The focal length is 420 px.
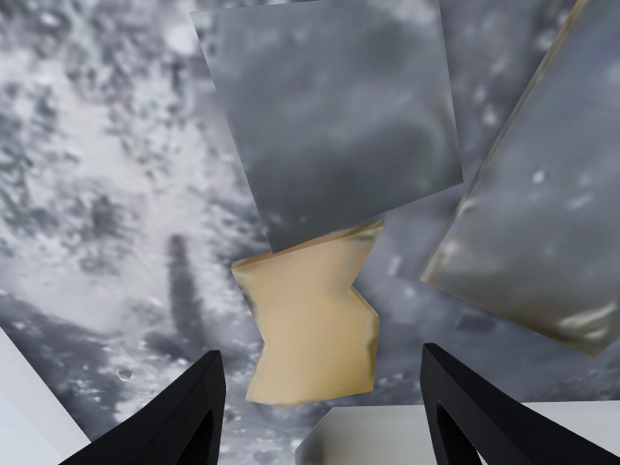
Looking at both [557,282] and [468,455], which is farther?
[557,282]

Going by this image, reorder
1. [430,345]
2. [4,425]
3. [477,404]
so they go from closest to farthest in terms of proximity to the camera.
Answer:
1. [477,404]
2. [430,345]
3. [4,425]

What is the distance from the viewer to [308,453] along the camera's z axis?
0.451ft

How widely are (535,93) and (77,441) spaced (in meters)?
0.177

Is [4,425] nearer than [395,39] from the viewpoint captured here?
No

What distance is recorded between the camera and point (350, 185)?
99mm

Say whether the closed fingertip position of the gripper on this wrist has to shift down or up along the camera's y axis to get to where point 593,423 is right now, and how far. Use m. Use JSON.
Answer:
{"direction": "down", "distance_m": 0.025}

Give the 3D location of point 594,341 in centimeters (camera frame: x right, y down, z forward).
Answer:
(8.6, 3.3, 12.8)

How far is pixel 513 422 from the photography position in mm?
69

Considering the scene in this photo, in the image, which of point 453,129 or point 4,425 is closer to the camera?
point 453,129

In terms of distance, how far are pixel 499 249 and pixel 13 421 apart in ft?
0.497

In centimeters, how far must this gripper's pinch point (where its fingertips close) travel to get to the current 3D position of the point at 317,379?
2.4

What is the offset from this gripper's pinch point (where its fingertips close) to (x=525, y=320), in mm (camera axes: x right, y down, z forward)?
(59, -10, 9)

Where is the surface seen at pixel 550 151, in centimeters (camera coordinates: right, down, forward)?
(5.4, -1.8, 9.5)

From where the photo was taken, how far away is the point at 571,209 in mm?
103

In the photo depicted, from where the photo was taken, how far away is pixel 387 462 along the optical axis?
12.5 cm

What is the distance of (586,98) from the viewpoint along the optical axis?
0.089 meters

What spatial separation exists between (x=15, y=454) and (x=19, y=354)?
0.123 feet

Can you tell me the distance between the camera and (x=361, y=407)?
147mm

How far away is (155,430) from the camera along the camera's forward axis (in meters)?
0.071

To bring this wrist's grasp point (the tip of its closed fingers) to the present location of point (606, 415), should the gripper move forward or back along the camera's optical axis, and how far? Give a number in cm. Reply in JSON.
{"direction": "forward", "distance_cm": 2.3}

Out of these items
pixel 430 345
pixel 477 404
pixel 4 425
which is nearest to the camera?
pixel 477 404

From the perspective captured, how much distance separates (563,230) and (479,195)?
0.026m

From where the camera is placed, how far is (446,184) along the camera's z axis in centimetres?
10.0

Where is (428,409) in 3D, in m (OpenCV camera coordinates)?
(0.030, 0.045, 0.108)
